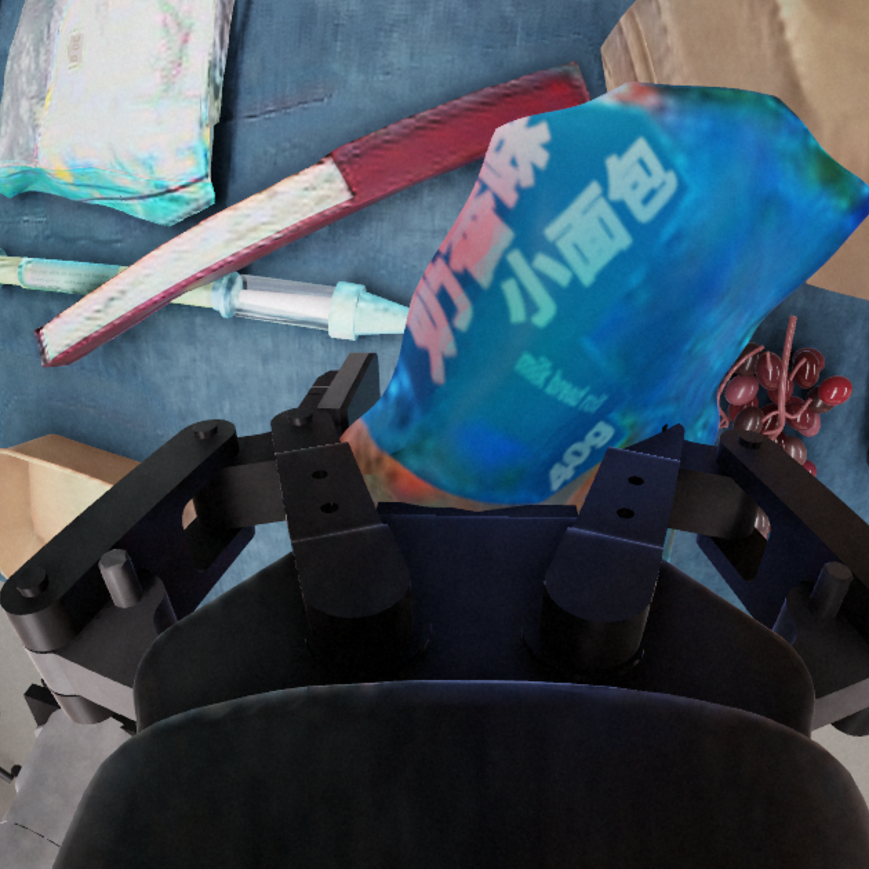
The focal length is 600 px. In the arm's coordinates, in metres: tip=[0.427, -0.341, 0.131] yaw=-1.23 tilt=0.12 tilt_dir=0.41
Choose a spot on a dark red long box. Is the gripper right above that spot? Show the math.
Dark red long box: pixel (242, 224)
Where the gripper would land: (480, 297)
Offset right in the picture ≈ -0.120 m
Offset up in the picture ≈ 0.044 m
Picture right, in the arm's axes = (cos(yaw), sin(yaw)) = (cos(-1.23), sin(-1.23)) = (0.334, -0.942)
Picture up, in the arm's axes = (-sin(yaw), cos(yaw)) = (0.942, 0.334)
Move = offset right × picture right + offset up × picture up = -0.120 × (0.334, -0.942) + 0.044 × (0.942, 0.334) = (0.001, 0.128) m
Target = tip + move = (0.427, -0.341) + (0.001, 0.128) = (0.428, -0.213) m
Distance to move = √(0.001² + 0.128²) = 0.128 m
Lined up (within 0.02 m)? 0.128 ≥ 0.02, so no
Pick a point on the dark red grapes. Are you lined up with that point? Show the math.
Dark red grapes: pixel (742, 408)
Where the gripper would land: (480, 297)
Offset right in the picture ≈ 0.154 m
Offset up in the picture ≈ -0.054 m
Picture right, in the arm's axes = (cos(yaw), sin(yaw)) = (cos(-1.23), sin(-1.23)) = (0.334, -0.942)
Picture up, in the arm's axes = (-sin(yaw), cos(yaw)) = (0.942, 0.334)
Move = offset right × picture right + offset up × picture up = 0.154 × (0.334, -0.942) + (-0.054) × (0.942, 0.334) = (0.001, -0.163) m
Target = tip + move = (0.427, -0.341) + (0.001, -0.163) = (0.428, -0.504) m
Distance to move = √(0.001² + (-0.163)²) = 0.163 m
Lined up (within 0.02 m)? 0.163 ≥ 0.02, so no
